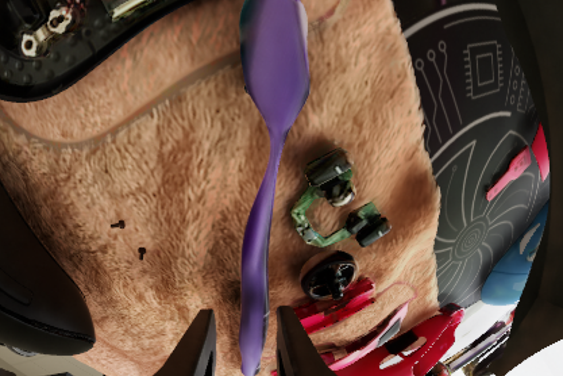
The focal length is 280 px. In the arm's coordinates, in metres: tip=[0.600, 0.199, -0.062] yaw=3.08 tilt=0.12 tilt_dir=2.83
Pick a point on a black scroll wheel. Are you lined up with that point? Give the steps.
Black scroll wheel: pixel (335, 269)
Where the gripper would land: (243, 304)
Gap right in the picture ≈ 0.035 m
Gap up in the picture ≈ 0.010 m
Picture right, in the arm's axes = (cos(yaw), sin(yaw)) = (cos(3.08), sin(3.08)) = (-0.998, 0.062)
Picture up, in the arm's axes = (-sin(yaw), cos(yaw)) = (-0.062, -0.998)
Move = gap right × picture right + gap up × picture up = 0.035 × (-0.998, 0.062) + 0.010 × (-0.062, -0.998) = (-0.036, -0.008) m
New position = tip + move = (0.600, 0.199) + (-0.036, -0.008) = (0.564, 0.191) m
Distance to move = √((-0.036)² + (-0.008)²) = 0.037 m
Lined up (within 0.02 m)? 0.037 ≥ 0.02, so no
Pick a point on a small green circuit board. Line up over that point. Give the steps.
Small green circuit board: pixel (334, 171)
Where the gripper would land: (243, 304)
Gap right in the picture ≈ 0.028 m
Gap up in the picture ≈ 0.053 m
Picture right, in the arm's axes = (cos(yaw), sin(yaw)) = (cos(3.08), sin(3.08)) = (-0.998, 0.062)
Picture up, in the arm's axes = (-sin(yaw), cos(yaw)) = (-0.062, -0.998)
Move = gap right × picture right + gap up × picture up = 0.028 × (-0.998, 0.062) + 0.053 × (-0.062, -0.998) = (-0.031, -0.051) m
New position = tip + move = (0.600, 0.199) + (-0.031, -0.051) = (0.569, 0.148) m
Distance to move = √((-0.031)² + (-0.051)²) = 0.060 m
Lined up already (within 0.02 m)? 0.060 ≥ 0.02, so no
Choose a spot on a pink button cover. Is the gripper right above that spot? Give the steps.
Pink button cover: pixel (519, 162)
Where the gripper would land: (243, 304)
Gap right in the picture ≈ 0.150 m
Gap up in the picture ≈ 0.050 m
Picture right, in the arm's axes = (cos(yaw), sin(yaw)) = (cos(3.08), sin(3.08)) = (-0.998, 0.062)
Picture up, in the arm's axes = (-sin(yaw), cos(yaw)) = (-0.062, -0.998)
Move = gap right × picture right + gap up × picture up = 0.150 × (-0.998, 0.062) + 0.050 × (-0.062, -0.998) = (-0.153, -0.041) m
New position = tip + move = (0.600, 0.199) + (-0.153, -0.041) = (0.447, 0.158) m
Distance to move = √((-0.153)² + (-0.041)²) = 0.158 m
Lined up (within 0.02 m)? 0.158 ≥ 0.02, so no
